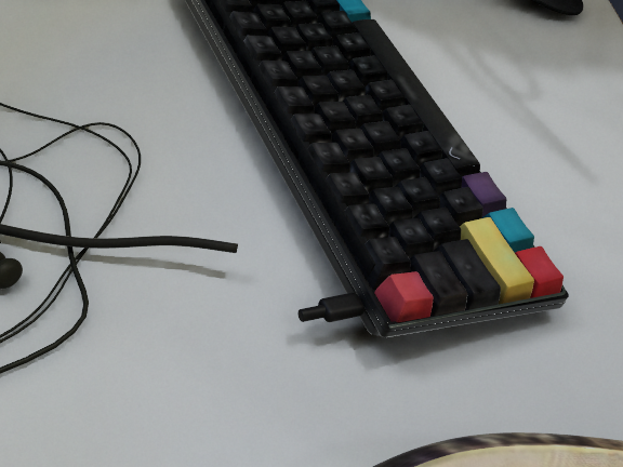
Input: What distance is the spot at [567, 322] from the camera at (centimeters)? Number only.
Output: 42.9
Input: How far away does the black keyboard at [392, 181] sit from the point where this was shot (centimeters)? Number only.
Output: 41.2
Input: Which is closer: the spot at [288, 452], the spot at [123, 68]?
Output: spot at [288, 452]
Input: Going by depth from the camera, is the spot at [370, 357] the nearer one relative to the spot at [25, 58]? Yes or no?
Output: Yes
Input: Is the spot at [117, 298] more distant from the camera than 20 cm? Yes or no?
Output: Yes
